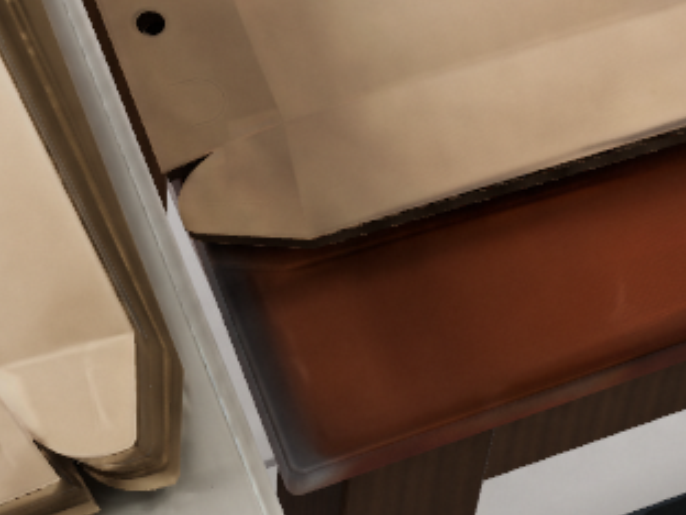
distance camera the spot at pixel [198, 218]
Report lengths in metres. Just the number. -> 0.996
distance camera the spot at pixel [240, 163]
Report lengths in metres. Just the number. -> 1.010
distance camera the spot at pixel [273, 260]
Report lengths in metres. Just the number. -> 1.007
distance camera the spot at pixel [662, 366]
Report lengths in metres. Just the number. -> 1.014
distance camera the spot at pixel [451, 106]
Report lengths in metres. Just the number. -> 1.026
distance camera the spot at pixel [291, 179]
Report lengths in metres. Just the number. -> 1.008
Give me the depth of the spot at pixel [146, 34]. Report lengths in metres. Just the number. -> 1.040
